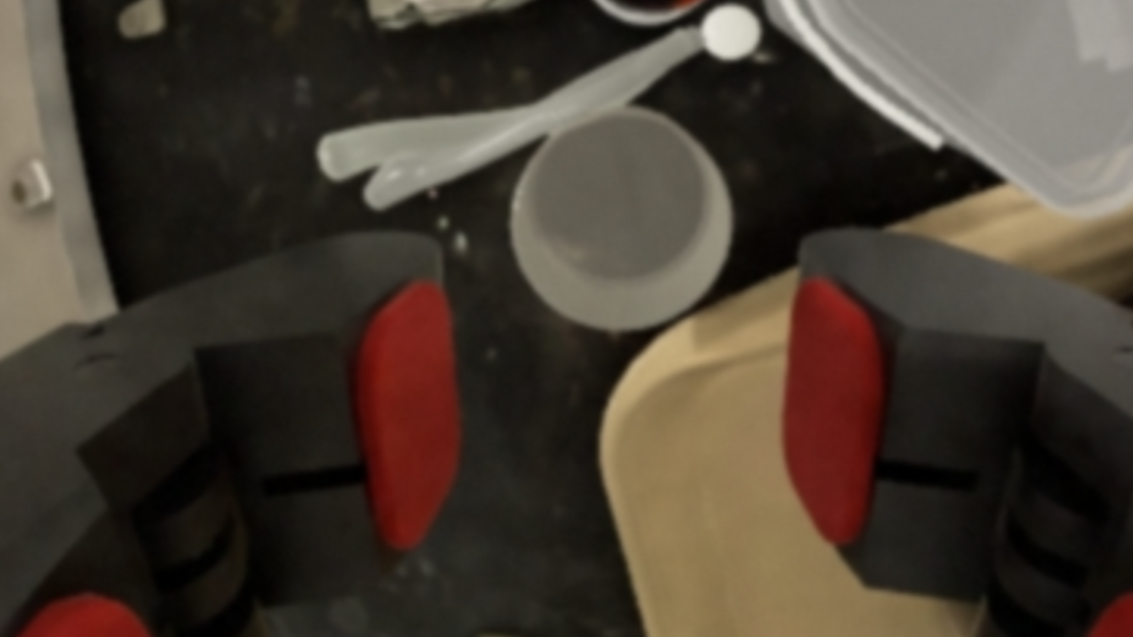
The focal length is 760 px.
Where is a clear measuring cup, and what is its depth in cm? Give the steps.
Location: (632, 218)
Edges: (621, 107), (621, 328)
Span in pixels = 328 − 107 = 221 px
Real span ≈ 4.8 cm
Depth = focal length × real span ÷ span in pixels = 760 × 4.8 ÷ 221 = 16.5 cm
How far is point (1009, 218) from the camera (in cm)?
16.6
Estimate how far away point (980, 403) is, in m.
0.08
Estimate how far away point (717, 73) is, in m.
0.19
